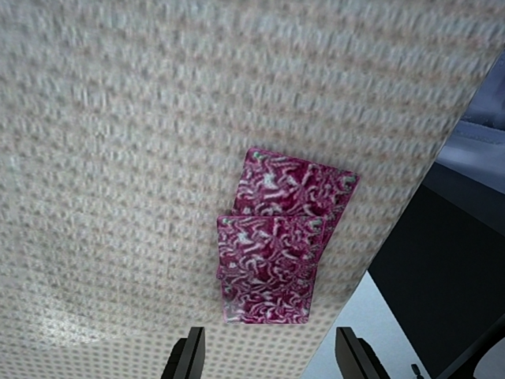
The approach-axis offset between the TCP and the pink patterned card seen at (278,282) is 0.4 inches.
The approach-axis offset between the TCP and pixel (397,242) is 5.8 inches.
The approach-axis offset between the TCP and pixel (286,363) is 1.8 inches.
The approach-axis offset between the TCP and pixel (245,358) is 1.7 inches.
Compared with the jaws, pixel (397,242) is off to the right.
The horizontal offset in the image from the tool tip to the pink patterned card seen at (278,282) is 0.2 inches right.
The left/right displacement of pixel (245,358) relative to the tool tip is 0.6 inches left.
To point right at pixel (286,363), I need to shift 0.7 inches right and 2.6 inches down.
